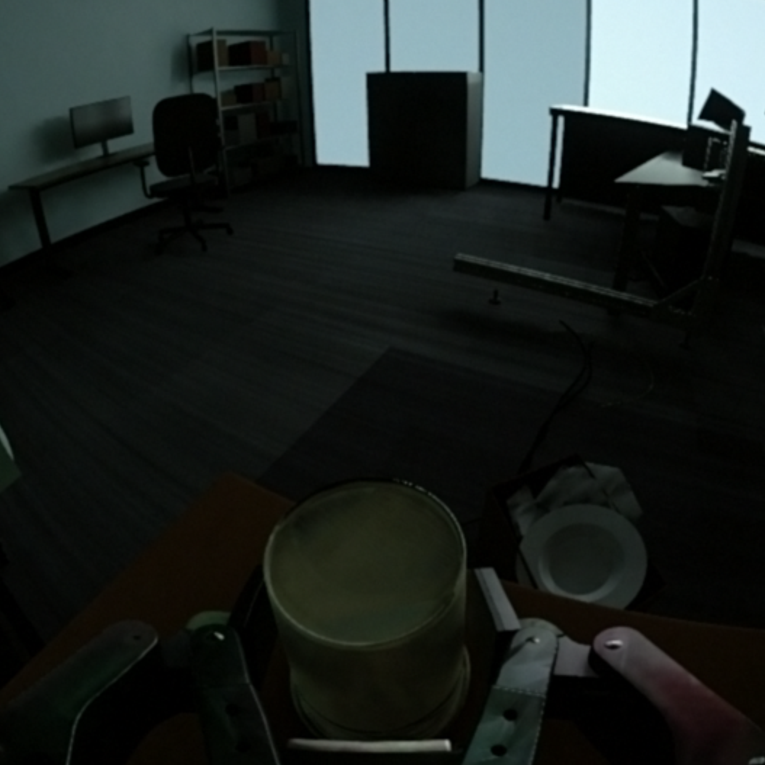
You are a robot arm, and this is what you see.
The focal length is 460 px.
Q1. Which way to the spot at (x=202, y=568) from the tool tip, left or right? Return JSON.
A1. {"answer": "left"}

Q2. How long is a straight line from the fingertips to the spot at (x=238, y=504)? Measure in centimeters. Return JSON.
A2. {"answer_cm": 12.5}

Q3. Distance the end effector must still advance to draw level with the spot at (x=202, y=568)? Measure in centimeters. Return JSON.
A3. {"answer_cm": 6.0}

